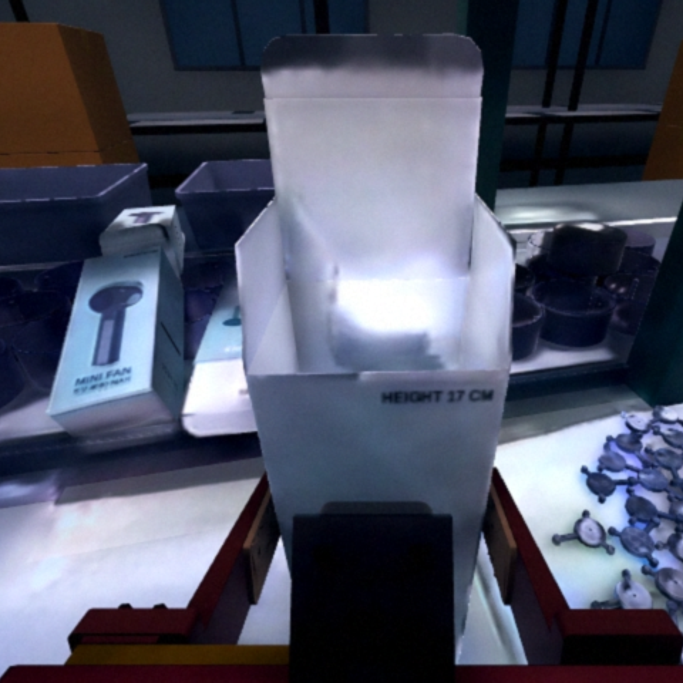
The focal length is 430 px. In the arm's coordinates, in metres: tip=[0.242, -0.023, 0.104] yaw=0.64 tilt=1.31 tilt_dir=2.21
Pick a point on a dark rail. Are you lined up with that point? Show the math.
Dark rail: at (115, 450)
Going straight down, the gripper lands at: (385, 632)
Error right in the picture ~ -0.200 m
Error up in the picture ~ 0.120 m
Picture right, in the arm's axes = (cos(yaw), sin(yaw)) = (cos(0.64), sin(0.64)) = (0.802, 0.597)
Picture up, in the arm's axes = (-sin(yaw), cos(yaw)) = (-0.597, 0.802)
Move = error right * picture right + error up * picture up = -0.200 * (0.802, 0.597) + 0.120 * (-0.597, 0.802) = (-0.232, -0.023) m
Goal = tip + move = (0.242, -0.023) + (-0.232, -0.023) = (0.010, -0.046) m
Length of the move = sqrt((-0.232)**2 + (-0.023)**2) = 0.233 m
Lined up (within 0.02 m)? 0.233 >= 0.02, so no
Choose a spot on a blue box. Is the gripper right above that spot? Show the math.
Blue box: at (141, 370)
Going straight down, the gripper lands at: (385, 632)
Error right in the picture ~ -0.179 m
Error up in the picture ~ 0.150 m
Picture right, in the arm's axes = (cos(yaw), sin(yaw)) = (cos(0.64), sin(0.64)) = (0.802, 0.597)
Picture up, in the arm's axes = (-sin(yaw), cos(yaw)) = (-0.597, 0.802)
Move = error right * picture right + error up * picture up = -0.179 * (0.802, 0.597) + 0.150 * (-0.597, 0.802) = (-0.233, 0.013) m
Goal = tip + move = (0.242, -0.023) + (-0.233, 0.013) = (0.009, -0.010) m
Length of the move = sqrt((-0.233)**2 + 0.013**2) = 0.233 m
Lined up (within 0.02 m)? 0.233 >= 0.02, so no
